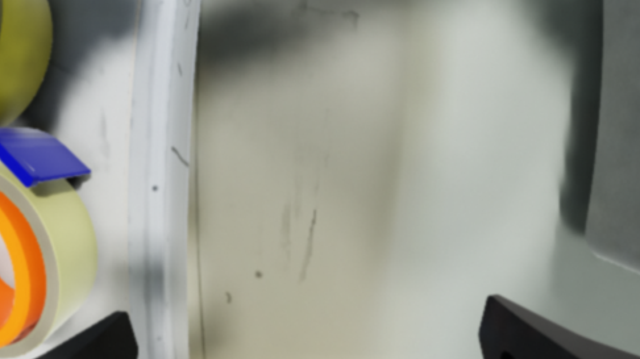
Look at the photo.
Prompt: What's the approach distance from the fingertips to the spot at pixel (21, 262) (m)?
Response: 0.045

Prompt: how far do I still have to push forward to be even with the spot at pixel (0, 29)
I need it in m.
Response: 0.088

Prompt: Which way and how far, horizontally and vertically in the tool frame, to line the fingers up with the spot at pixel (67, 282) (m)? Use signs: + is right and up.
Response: (-0.100, -0.034)

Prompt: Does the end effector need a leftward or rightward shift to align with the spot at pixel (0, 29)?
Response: left

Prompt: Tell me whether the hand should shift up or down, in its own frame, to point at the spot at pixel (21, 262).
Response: down

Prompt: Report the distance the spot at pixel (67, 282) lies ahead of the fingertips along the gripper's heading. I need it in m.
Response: 0.059

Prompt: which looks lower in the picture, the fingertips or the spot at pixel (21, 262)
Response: the fingertips

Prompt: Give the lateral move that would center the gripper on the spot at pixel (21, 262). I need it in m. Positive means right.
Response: -0.110

